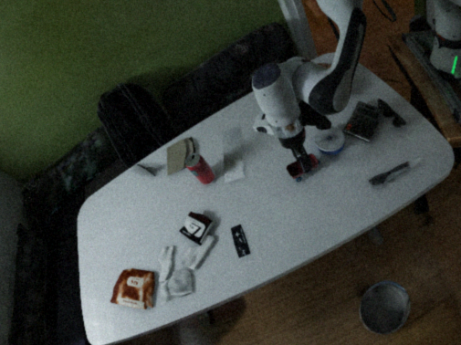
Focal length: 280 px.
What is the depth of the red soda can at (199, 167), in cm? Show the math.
Physical size ≈ 13.0 cm
Edges: (188, 155), (212, 181)
Size in the image = √((212 − 188)² + (181 − 155)²) = 35 px
Depth = focal length × physical size / size in the image = 280 × 13.0 / 35 = 104.0 cm
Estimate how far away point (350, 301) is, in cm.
121.2
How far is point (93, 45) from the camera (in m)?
1.270
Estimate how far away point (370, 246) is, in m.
1.271
